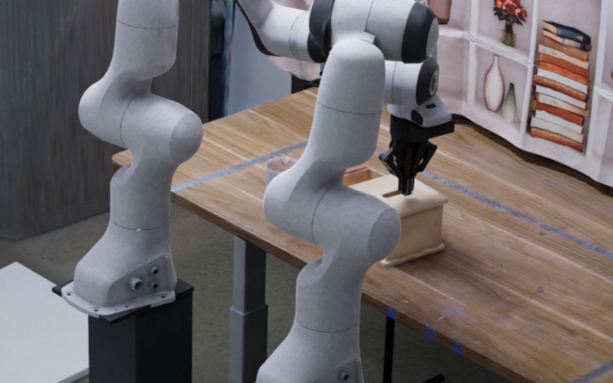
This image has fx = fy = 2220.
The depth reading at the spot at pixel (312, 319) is 12.3 ft.
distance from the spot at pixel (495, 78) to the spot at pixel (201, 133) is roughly 3.2 ft
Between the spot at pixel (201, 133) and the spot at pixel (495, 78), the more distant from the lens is the spot at pixel (495, 78).
